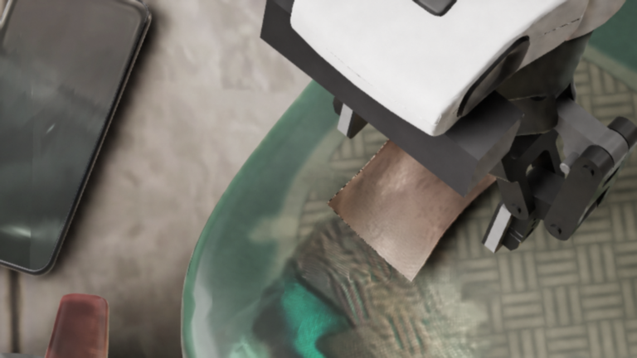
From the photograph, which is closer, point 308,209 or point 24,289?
point 308,209

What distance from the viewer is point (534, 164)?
0.787m

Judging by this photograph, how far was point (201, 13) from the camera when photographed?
1009 mm

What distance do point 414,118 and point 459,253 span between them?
0.219 meters

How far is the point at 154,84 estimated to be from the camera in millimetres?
999

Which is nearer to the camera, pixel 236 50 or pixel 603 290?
pixel 603 290

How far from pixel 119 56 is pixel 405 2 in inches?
15.00

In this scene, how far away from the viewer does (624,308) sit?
2.735 ft

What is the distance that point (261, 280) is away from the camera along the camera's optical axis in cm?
84.3

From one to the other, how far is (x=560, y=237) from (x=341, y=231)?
0.116 metres

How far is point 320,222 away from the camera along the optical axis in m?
0.852

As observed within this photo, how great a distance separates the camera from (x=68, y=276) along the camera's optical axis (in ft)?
3.185

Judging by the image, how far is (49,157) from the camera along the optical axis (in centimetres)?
98.0

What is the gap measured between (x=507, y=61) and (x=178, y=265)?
35.9 centimetres

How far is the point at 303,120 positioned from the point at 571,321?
143mm

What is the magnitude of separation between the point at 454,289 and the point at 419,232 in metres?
0.028

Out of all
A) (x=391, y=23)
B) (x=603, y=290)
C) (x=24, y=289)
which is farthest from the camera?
(x=24, y=289)

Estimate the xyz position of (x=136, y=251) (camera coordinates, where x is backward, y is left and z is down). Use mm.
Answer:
(-973, 88, 35)

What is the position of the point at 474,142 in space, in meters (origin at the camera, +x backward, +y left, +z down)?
(-0.646, -0.050, -0.012)

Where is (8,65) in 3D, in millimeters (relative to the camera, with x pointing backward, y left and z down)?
(-995, 154, -56)

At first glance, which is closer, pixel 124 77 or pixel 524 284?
pixel 524 284

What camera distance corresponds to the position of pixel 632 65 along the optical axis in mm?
865

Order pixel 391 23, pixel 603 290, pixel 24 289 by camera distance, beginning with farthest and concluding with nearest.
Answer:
pixel 24 289 → pixel 603 290 → pixel 391 23
